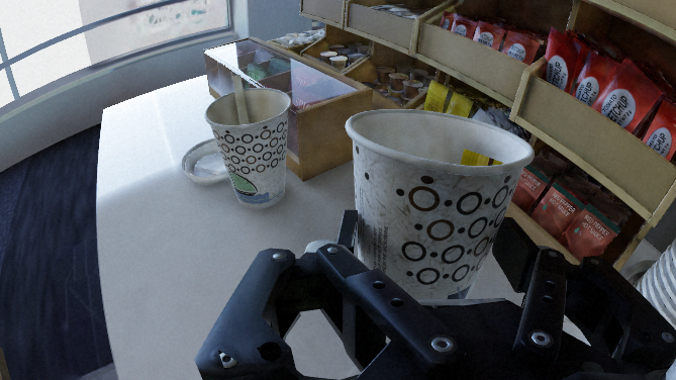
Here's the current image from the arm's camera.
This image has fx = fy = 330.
In this image, the paper cup at (260, 175) sits on the gripper's left.
In the left-right direction, pixel (561, 6) is displaced from the claw by 0.217 m to the right.
In the camera picture, the vertical way to aim at pixel (561, 6) is up.
Relative to the gripper's fingertips, pixel (465, 147) is positioned 0.025 m to the right, 0.035 m up and 0.026 m forward.
Centering the tool tip on pixel (217, 166) calls for a sideways translation of 0.230 m to the left.
